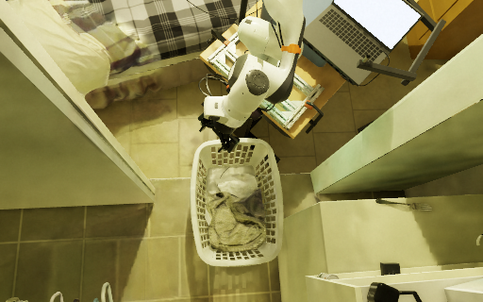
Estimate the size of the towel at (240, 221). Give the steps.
True span ≈ 27.6 cm
Opposite edges: (206, 221), (261, 221)
Apparent span = 261 − 206 = 55 px
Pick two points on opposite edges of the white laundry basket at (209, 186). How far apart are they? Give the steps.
True span ≈ 43.4 cm
Opposite edges: (189, 202), (282, 202)
Apparent span = 282 − 189 = 93 px
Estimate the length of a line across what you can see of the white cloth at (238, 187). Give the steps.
True span ≈ 14.8 cm
Opposite edges: (232, 174), (244, 198)
Apparent span = √((244 − 232)² + (198 − 174)²) = 27 px
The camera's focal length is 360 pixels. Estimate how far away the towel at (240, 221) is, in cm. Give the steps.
Distance = focal length × true span / apparent span = 360 × 27.6 / 55 = 180.7 cm
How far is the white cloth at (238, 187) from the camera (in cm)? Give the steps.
Distance = focal length × true span / apparent span = 360 × 14.8 / 27 = 197.3 cm
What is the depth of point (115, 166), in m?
1.106
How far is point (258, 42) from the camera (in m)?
1.309
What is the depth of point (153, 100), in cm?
245.2
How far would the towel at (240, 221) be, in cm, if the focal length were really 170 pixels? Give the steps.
Distance = focal length × true span / apparent span = 170 × 27.6 / 55 = 85.3 cm
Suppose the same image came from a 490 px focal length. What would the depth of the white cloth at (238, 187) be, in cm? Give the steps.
Distance = focal length × true span / apparent span = 490 × 14.8 / 27 = 268.6 cm
